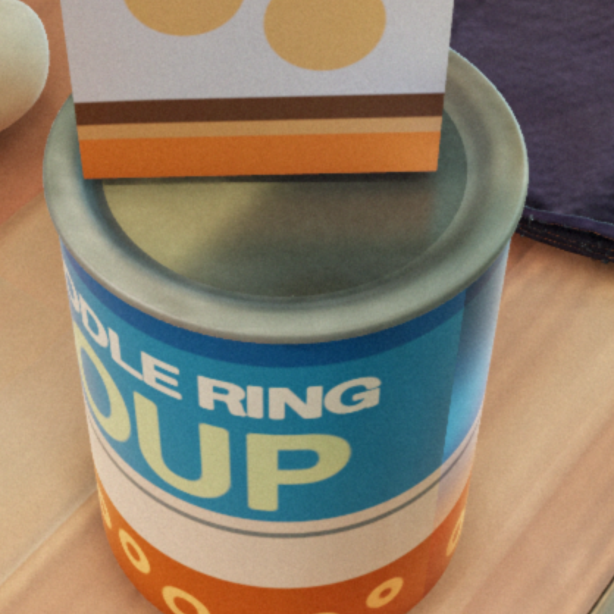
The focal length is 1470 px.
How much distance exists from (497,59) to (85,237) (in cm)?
16.3

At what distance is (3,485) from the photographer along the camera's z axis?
10.28 inches

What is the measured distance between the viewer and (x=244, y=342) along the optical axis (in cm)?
18.2

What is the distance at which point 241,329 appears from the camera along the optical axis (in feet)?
0.59

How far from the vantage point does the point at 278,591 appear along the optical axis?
0.23 meters

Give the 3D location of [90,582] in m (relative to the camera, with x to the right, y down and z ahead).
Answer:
(-0.037, 0.046, 0.249)

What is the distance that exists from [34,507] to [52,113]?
0.10m

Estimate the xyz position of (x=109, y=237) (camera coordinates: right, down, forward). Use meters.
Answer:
(-0.026, -0.009, 0.190)

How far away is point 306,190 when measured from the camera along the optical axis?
19.8 centimetres

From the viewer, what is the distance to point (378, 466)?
0.21m

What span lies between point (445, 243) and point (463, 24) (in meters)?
0.16

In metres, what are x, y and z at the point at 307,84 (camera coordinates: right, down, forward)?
(0.000, -0.028, 0.186)

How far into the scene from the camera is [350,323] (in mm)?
180

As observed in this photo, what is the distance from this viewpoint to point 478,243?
0.622 ft

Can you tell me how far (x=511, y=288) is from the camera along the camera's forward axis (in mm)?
294
